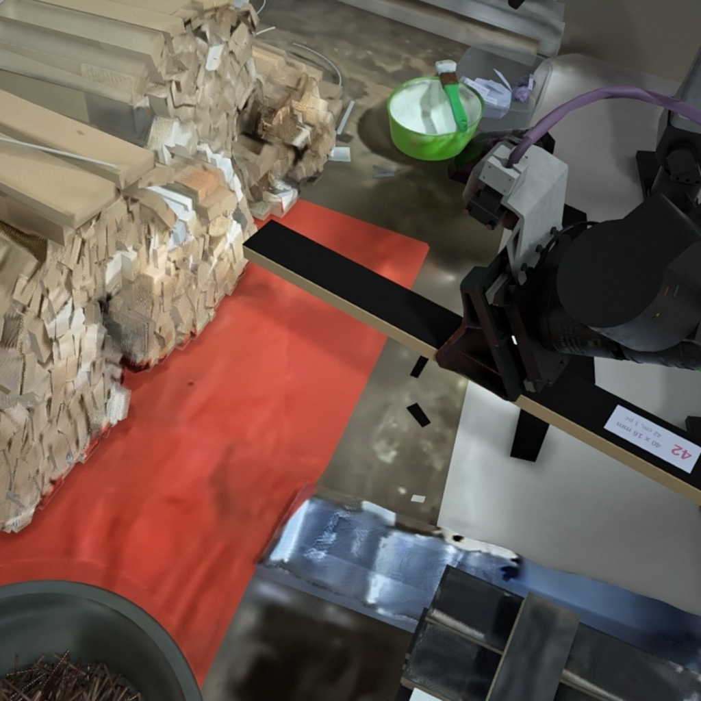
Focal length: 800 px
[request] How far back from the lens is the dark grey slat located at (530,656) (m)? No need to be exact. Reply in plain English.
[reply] 0.55 m from the camera.
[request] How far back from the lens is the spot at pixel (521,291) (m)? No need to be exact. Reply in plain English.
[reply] 0.49 m from the camera.
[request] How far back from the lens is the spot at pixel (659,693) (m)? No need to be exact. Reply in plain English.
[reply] 0.56 m from the camera.
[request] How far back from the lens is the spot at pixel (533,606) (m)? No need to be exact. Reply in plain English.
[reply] 0.57 m from the camera.
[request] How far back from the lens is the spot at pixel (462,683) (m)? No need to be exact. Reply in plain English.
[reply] 0.56 m from the camera.
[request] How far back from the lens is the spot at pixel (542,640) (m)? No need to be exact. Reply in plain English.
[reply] 0.56 m from the camera.
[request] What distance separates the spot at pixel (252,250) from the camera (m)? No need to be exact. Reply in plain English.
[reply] Somewhere near 0.67 m.
